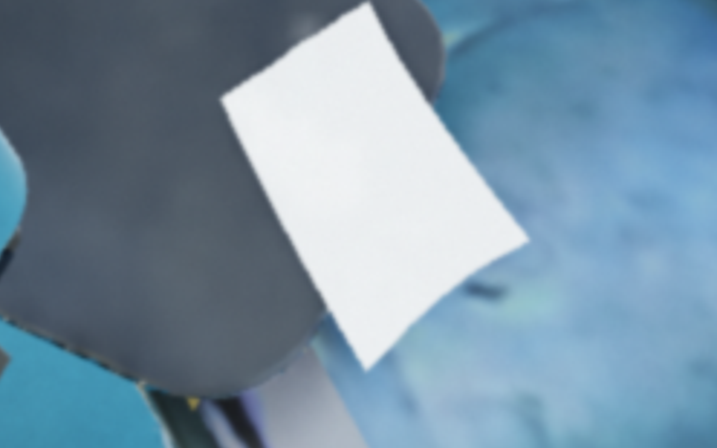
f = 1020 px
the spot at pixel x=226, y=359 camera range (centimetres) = 19.8
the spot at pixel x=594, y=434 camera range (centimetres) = 22.3
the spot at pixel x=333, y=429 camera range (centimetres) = 22.2
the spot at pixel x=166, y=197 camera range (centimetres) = 21.3
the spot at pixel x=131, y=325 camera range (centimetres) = 20.1
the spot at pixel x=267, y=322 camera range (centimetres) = 20.2
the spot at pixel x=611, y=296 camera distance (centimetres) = 23.8
